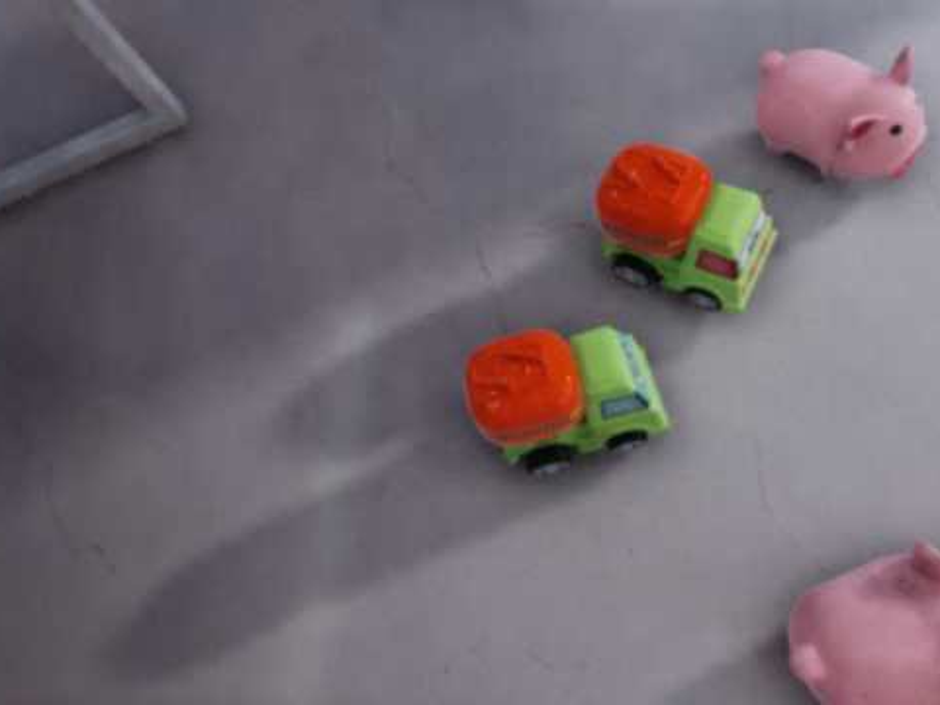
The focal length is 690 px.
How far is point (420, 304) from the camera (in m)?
0.236
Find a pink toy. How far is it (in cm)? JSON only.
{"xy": [854, 655], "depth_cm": 14.5}
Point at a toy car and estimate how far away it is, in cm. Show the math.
Pixel: (658, 224)
Opposite edges: (596, 192), (761, 266)
Size in pixels = √((761 − 596)² + (266 − 192)²) = 181 px
True size ≈ 5.3 cm
Depth = focal length × true size ÷ size in pixels = 690 × 5.3 ÷ 181 = 20.2 cm
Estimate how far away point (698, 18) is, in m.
0.253
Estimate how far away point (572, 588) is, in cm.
19.0
